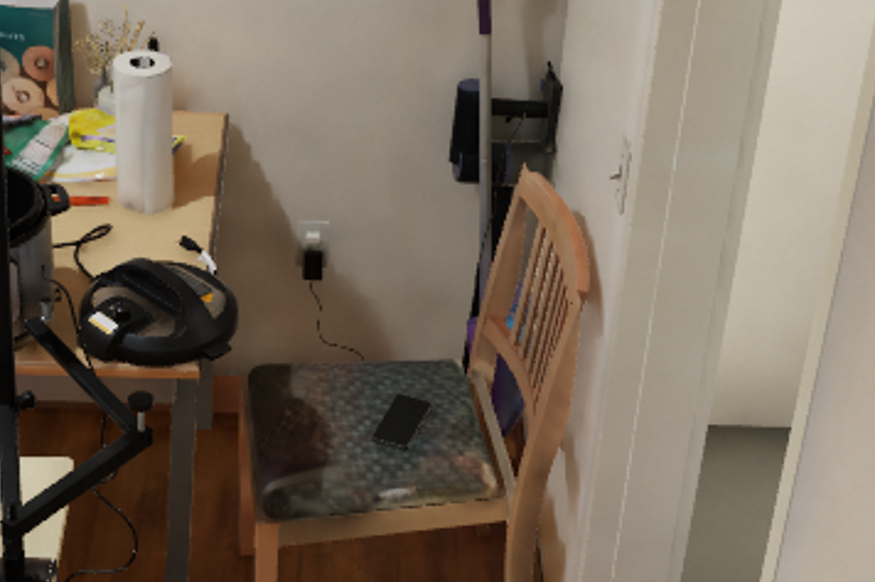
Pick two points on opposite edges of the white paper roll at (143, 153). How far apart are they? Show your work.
Actual size ~ 30.0 cm
Opposite edges: (141, 51), (145, 215)
Size in the image = sqrt((145 - 141)**2 + (215 - 51)**2) = 164 px
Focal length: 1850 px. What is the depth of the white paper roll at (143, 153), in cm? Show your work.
Distance = focal length * actual size / size in the image = 1850 * 30.0 / 164 = 338.4 cm
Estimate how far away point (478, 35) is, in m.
3.720
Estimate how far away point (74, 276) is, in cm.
318.2
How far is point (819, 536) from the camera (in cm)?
170.2
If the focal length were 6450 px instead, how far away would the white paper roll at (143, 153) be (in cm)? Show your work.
Distance = focal length * actual size / size in the image = 6450 * 30.0 / 164 = 1179.9 cm
